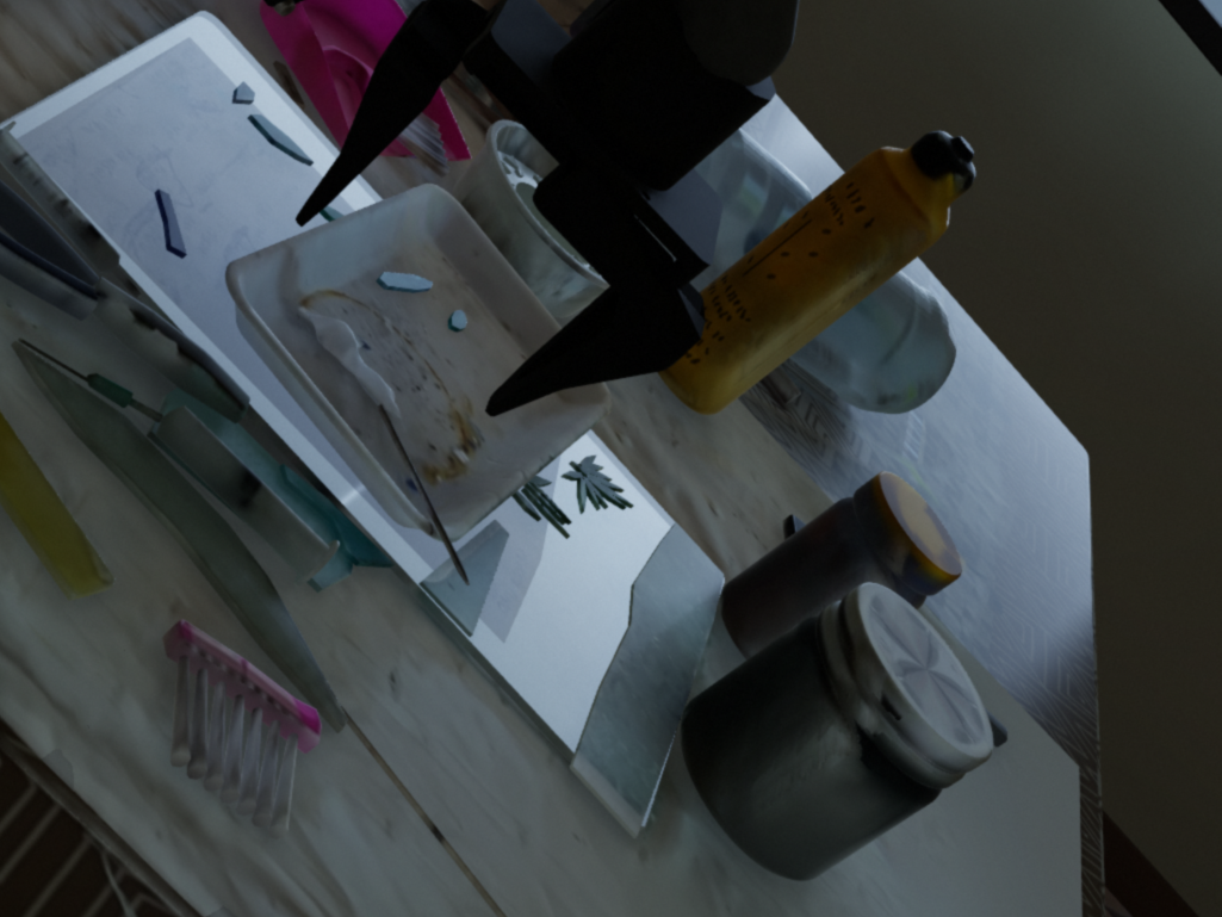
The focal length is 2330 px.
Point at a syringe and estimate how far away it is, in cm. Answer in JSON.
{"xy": [272, 521], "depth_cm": 89.8}
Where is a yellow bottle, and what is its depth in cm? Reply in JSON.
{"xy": [888, 228], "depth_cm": 128.3}
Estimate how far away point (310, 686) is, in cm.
87.2
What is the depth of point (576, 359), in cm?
77.3
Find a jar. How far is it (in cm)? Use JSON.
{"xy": [777, 739], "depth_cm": 104.2}
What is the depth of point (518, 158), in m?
1.321
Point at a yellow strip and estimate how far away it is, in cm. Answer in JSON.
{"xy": [47, 524], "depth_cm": 80.8}
